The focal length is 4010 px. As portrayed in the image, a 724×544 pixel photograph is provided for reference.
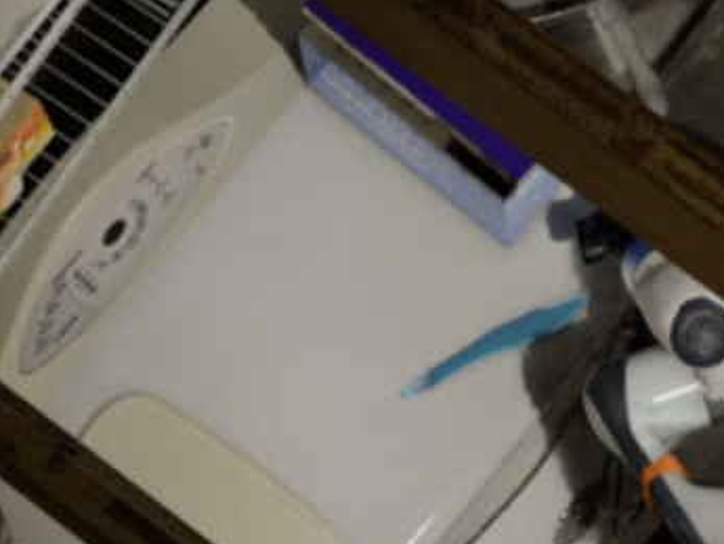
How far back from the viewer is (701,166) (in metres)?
2.651

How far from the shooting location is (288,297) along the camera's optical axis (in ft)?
14.176

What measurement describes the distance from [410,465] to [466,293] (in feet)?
0.647

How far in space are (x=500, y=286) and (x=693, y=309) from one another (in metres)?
0.397

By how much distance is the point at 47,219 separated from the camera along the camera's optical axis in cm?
419.0

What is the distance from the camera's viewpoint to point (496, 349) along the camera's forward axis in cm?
429.9

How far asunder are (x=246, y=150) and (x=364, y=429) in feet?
1.086

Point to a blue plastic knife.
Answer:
(546,322)

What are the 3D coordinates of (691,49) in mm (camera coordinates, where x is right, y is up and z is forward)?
(428, 289, 5198)

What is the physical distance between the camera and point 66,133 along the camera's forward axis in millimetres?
5177

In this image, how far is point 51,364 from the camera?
4278 mm

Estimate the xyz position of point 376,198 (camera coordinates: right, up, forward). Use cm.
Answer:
(1.6, 8.0, 434.1)

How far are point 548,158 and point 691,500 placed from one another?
1206mm

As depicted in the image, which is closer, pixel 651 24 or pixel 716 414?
pixel 716 414

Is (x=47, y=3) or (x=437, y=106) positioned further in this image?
(x=437, y=106)

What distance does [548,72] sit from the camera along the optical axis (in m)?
2.668

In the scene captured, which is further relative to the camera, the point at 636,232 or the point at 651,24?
the point at 651,24

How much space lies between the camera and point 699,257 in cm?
274.0
